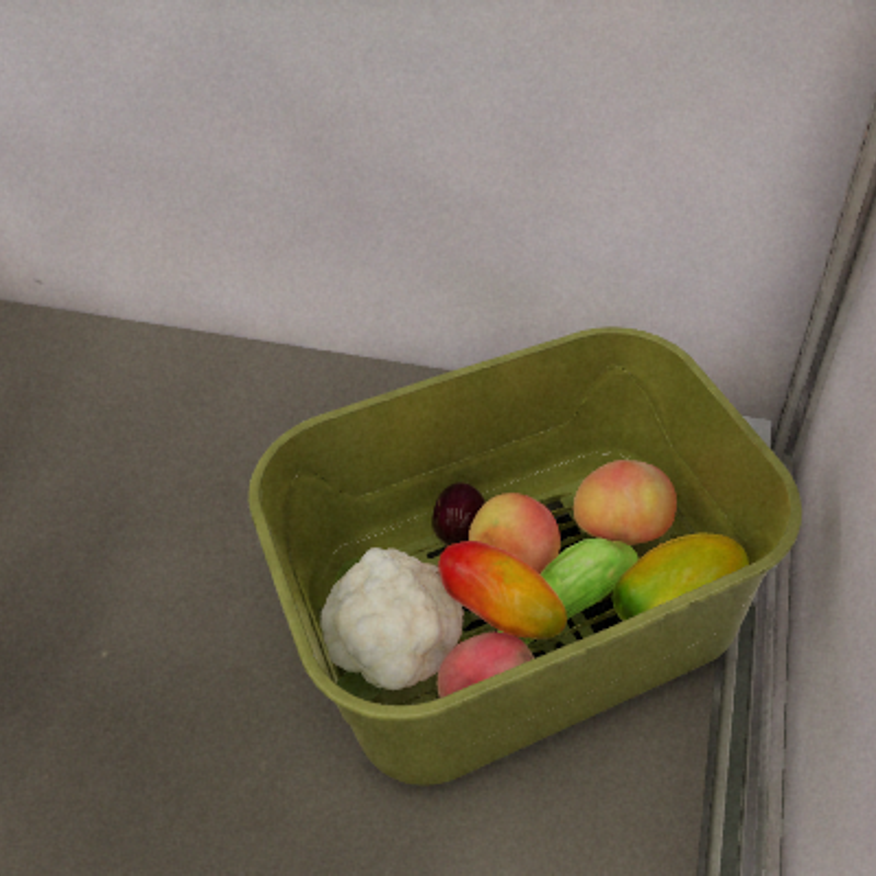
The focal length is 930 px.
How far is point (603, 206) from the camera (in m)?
0.835
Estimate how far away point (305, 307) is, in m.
1.012
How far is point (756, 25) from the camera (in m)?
0.689
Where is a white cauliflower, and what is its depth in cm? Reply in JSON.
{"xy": [393, 623], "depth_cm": 68.8}
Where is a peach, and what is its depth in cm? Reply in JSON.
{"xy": [616, 498], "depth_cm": 78.1}
